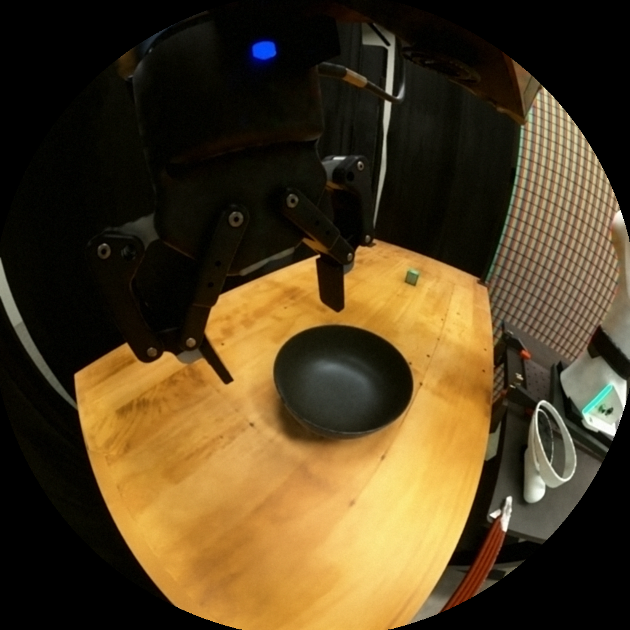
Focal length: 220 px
Is the controller seen at x=539, y=430 nearer the camera than point x=304, y=234 is?
no

Is the bowl seen at x=311, y=382 nearer the camera than point x=242, y=120 is?
no

Is point x=409, y=247 nearer the camera than point x=91, y=368 is?
no

Is point x=423, y=405 nearer the camera than point x=213, y=455 is?
no

What's the camera's distance to point x=128, y=317? Tell me briefly.
The depth is 6.5cm.

